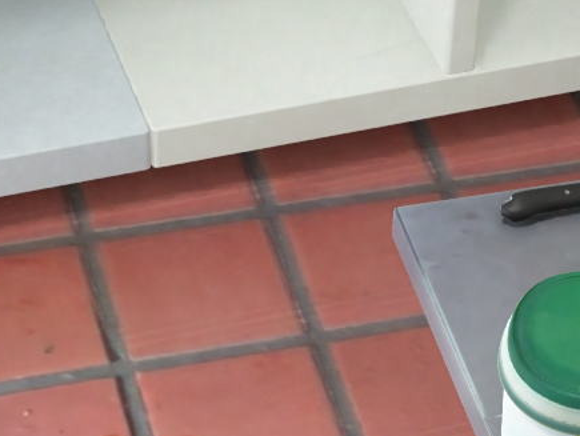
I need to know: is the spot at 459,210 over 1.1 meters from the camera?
yes
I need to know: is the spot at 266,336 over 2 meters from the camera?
yes
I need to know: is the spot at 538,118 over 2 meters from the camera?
yes
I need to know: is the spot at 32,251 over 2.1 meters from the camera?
yes
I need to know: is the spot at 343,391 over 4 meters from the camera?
no
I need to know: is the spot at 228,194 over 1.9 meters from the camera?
yes
